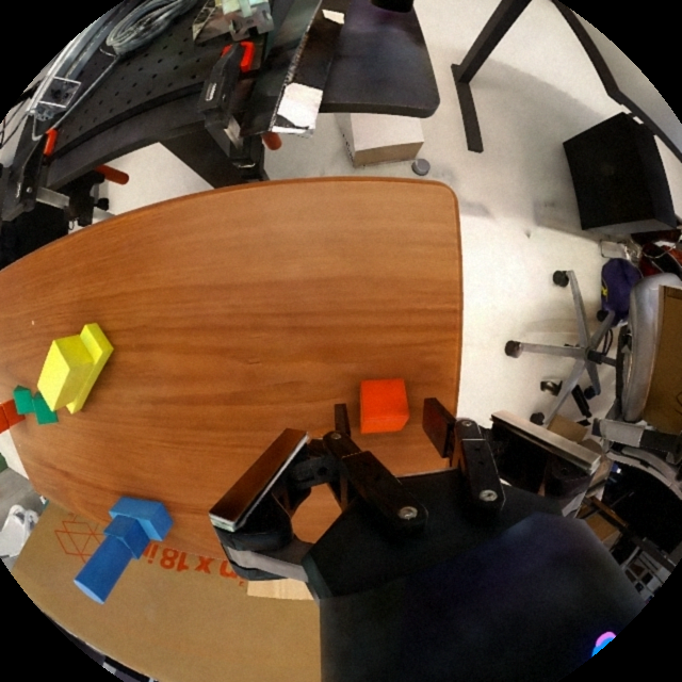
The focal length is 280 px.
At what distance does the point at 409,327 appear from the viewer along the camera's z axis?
17.7 cm

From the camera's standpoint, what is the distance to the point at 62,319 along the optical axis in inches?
6.48

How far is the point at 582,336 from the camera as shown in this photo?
32.34 inches

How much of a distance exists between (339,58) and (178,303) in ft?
0.833

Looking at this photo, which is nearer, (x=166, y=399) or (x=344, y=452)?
(x=344, y=452)

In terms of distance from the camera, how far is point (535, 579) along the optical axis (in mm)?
23

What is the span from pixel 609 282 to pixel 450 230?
140.4 cm

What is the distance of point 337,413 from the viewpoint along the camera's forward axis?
0.146 metres

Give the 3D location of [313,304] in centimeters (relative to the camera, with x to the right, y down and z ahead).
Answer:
(-1.7, -2.3, 17.3)

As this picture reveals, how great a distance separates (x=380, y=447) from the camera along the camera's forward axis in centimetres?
19.1

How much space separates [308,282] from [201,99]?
6.25 inches

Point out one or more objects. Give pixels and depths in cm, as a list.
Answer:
- yellow block (59, 369): 12.8 cm
- blue block (149, 515): 17.6 cm
- grey chair (635, 394): 43.5 cm
- computer (595, 153): 64.1 cm

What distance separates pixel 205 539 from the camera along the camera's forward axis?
0.206 m

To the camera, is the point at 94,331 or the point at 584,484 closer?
the point at 584,484

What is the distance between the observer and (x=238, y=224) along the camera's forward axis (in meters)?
0.162

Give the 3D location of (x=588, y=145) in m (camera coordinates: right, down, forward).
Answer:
(1.098, -0.866, 0.654)

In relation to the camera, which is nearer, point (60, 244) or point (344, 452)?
point (344, 452)

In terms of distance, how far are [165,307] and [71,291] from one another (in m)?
0.116
